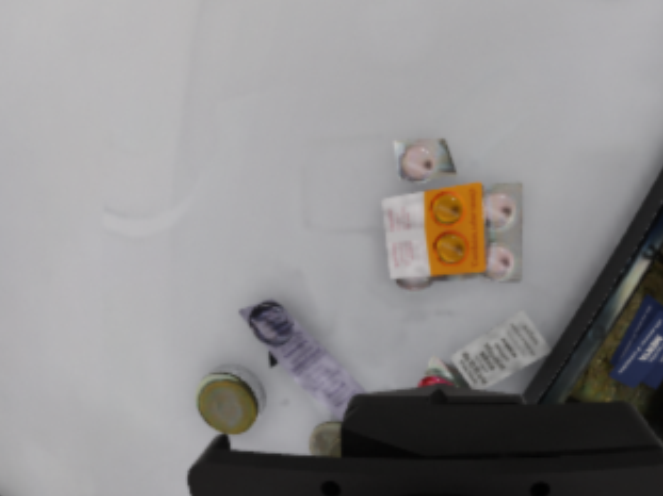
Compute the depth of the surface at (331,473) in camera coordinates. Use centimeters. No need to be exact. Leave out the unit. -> 10
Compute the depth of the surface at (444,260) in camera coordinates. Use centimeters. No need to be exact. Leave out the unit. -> 18
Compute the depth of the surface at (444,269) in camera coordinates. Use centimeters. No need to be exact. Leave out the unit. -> 19
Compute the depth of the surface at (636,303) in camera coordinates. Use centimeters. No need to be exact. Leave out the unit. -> 18
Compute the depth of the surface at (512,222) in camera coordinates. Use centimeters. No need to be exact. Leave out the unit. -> 18
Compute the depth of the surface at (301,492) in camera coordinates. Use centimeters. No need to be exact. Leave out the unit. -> 10
